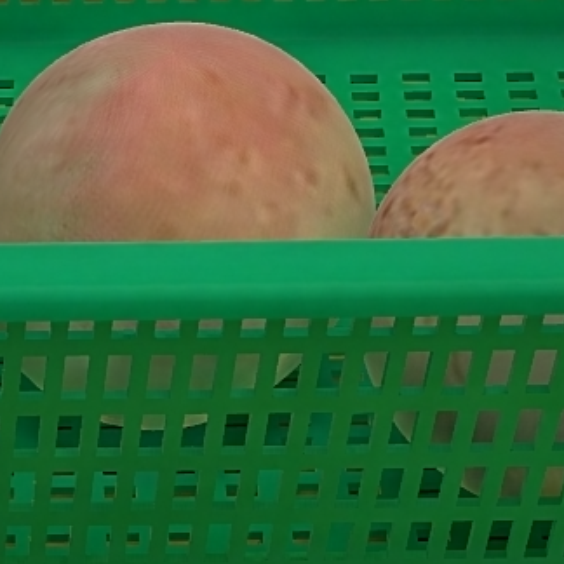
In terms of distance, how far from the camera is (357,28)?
32.03 inches

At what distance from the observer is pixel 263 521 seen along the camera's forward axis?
25.02 inches

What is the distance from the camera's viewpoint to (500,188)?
0.627 metres

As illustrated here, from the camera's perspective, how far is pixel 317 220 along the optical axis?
0.660 metres

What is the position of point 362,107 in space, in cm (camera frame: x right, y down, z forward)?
(1.9, -4.0, 79.1)

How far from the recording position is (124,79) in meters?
0.658

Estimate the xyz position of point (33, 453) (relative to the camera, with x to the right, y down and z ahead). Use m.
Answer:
(-0.045, 0.031, 0.617)

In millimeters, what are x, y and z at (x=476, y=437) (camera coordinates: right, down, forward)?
(36, 29, 630)

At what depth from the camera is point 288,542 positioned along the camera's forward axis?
2.179 feet

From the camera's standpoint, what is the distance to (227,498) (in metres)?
0.675

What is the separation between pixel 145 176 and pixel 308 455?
0.065 meters

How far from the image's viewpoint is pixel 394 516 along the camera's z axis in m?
0.635

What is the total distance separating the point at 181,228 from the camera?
64.4 cm
